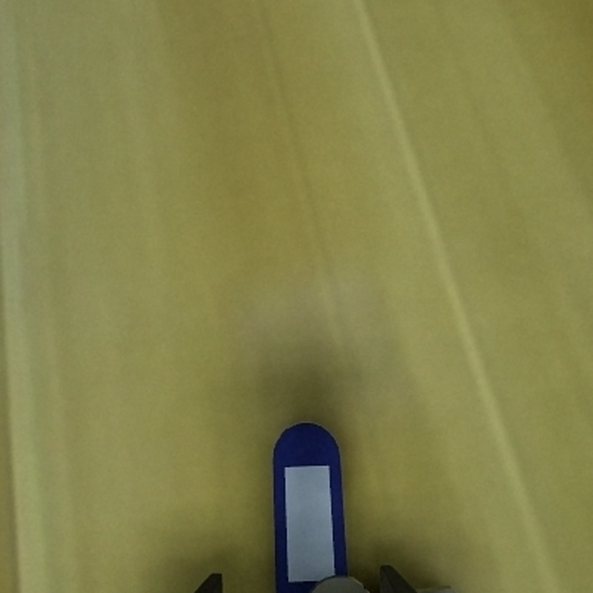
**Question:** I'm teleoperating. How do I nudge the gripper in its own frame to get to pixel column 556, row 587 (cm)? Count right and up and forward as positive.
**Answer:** (+8.1, -1.3, +1.6)

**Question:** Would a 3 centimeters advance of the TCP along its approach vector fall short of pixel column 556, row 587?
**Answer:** no

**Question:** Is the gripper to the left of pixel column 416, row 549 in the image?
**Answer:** yes

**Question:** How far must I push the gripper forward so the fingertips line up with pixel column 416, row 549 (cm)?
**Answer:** 2.0

